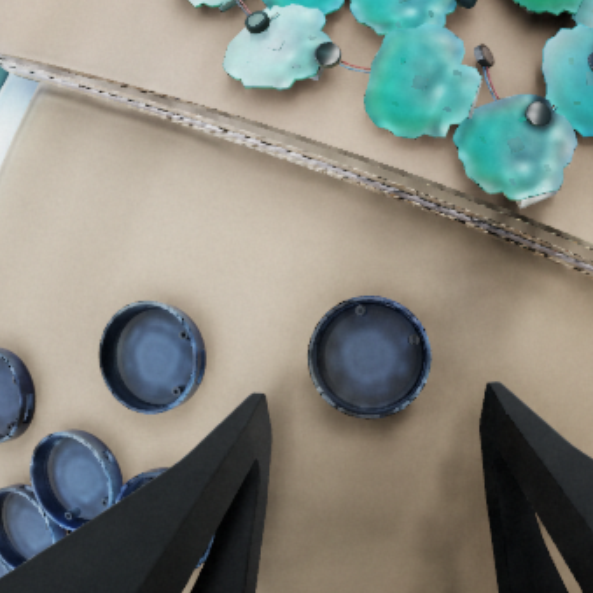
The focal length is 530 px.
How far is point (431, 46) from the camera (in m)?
0.11
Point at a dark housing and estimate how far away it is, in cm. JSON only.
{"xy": [385, 350], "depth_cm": 13.3}
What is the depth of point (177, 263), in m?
0.14
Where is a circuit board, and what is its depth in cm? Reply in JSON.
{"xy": [413, 70], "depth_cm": 11.1}
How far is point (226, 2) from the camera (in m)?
0.12
